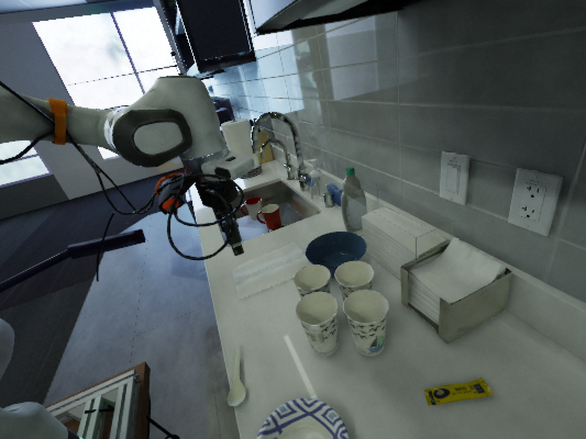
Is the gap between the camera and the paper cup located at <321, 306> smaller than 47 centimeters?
no
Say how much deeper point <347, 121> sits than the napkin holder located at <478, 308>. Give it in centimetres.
approx. 41.6 centimeters
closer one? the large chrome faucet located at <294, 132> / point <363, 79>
point <363, 79>
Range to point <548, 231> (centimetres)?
approx. 47.8 centimeters
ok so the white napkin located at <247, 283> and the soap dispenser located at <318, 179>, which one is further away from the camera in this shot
the soap dispenser
